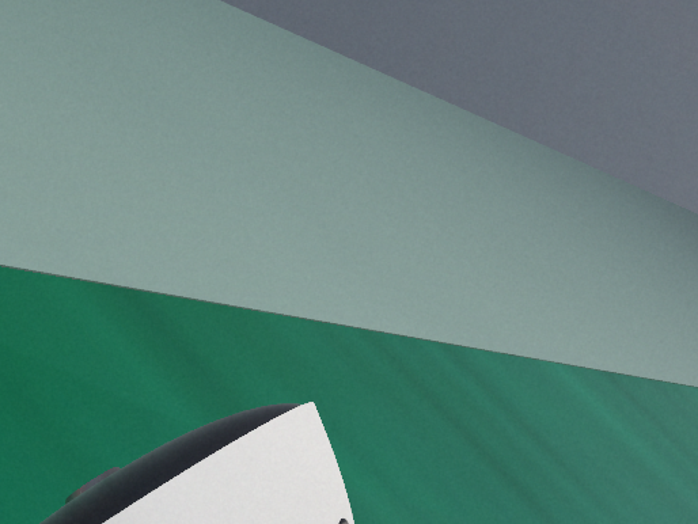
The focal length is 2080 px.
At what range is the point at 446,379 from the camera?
126.1cm

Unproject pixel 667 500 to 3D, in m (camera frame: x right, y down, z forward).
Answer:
(0.217, 0.162, 1.411)

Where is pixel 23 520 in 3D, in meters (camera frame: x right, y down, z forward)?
(-0.111, 0.088, 0.701)

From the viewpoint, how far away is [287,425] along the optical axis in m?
0.486

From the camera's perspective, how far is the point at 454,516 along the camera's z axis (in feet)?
3.427

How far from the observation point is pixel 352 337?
119.0 cm

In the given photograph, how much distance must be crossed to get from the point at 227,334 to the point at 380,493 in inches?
4.45

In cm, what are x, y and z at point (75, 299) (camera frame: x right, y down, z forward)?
(-12.1, 1.7, 91.8)

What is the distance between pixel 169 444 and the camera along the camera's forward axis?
48.6 centimetres

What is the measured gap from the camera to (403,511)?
39.20 inches

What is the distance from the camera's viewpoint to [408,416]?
1.136m

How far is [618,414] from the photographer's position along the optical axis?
1.530 meters

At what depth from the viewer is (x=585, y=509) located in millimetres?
1238
